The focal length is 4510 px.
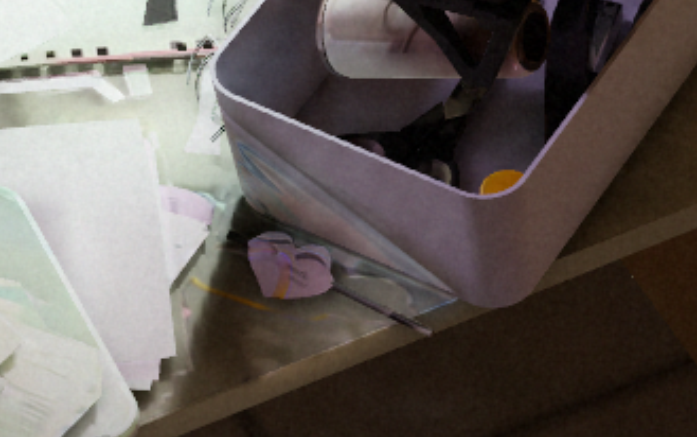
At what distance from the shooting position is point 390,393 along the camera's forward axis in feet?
10.685

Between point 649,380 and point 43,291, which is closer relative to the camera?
point 43,291

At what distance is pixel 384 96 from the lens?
2.339m

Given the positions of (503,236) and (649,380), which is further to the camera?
(649,380)

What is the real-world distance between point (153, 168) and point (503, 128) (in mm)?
182

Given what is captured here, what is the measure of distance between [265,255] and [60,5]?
20.6 cm

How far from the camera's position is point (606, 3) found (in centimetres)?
235.4

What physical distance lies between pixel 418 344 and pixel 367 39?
1.069m

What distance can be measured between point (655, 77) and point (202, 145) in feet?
0.773

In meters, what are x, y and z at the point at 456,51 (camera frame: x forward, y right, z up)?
(2.202, 0.053, 0.081)

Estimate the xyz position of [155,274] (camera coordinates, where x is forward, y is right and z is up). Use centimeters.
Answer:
(225.2, -9.6, -2.8)

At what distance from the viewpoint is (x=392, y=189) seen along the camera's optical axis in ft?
7.173

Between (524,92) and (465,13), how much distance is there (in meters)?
0.191

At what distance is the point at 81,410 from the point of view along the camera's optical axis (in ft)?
7.097

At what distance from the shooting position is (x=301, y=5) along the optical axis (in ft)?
7.498

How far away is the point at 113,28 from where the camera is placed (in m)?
2.365

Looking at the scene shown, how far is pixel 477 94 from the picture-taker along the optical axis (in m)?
2.331

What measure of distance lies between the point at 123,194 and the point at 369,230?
13.6 cm

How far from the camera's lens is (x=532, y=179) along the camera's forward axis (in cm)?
217.0

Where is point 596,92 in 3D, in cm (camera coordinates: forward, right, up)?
(220.8, 12.2, 6.2)
